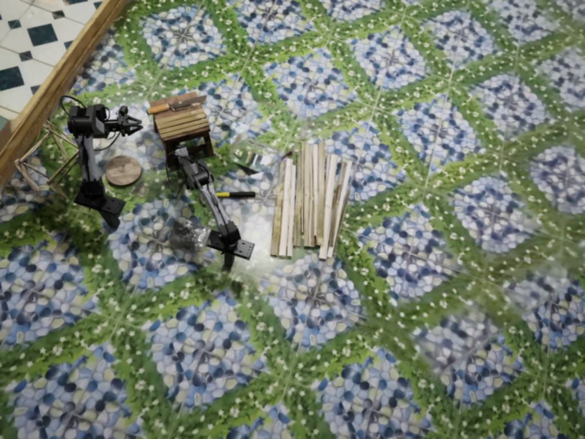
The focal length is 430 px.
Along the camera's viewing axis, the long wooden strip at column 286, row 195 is 241 centimeters out.
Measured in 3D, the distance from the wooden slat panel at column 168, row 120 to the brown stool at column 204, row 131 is 18 centimeters.
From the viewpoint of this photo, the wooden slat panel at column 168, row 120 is 219 centimeters away.
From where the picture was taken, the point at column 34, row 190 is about 221 centimeters away.
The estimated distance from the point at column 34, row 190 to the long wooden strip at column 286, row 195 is 130 centimeters.
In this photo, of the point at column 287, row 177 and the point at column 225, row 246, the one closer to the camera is the point at column 225, row 246.
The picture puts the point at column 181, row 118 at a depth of 220 centimeters.
